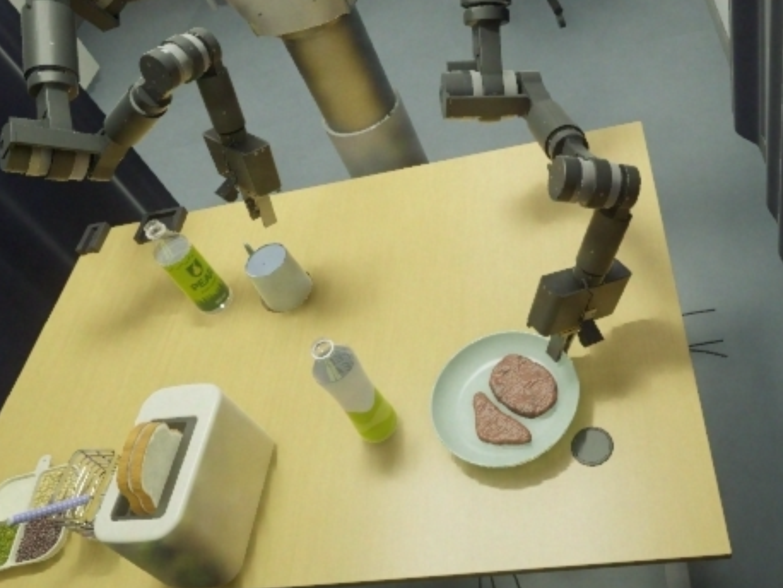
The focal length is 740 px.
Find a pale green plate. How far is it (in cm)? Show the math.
Position in the image: (460, 382)
Edges: (431, 399), (577, 399)
Size in the image = 577 - 431 = 146 px
Actual size ≈ 21.3 cm
Distance from the camera = focal length · actual size / size in the image = 740 · 21.3 / 146 = 108.0 cm
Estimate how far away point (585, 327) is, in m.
1.009
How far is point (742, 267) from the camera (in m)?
2.039
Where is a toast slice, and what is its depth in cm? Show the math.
Position in the image: (151, 481)
Edges: (139, 497), (165, 423)
Size in the image = √((165 - 139)² + (497 - 423)²) = 78 px
Actual size ≈ 9.5 cm
Distance from the camera = focal length · actual size / size in the image = 740 · 9.5 / 78 = 90.1 cm
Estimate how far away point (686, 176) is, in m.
2.324
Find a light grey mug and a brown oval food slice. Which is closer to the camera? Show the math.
Light grey mug: at (270, 276), depth ≈ 126.8 cm
Brown oval food slice: at (525, 393), depth ≈ 105.4 cm
Comparison: 105.4 < 126.8
Closer: brown oval food slice
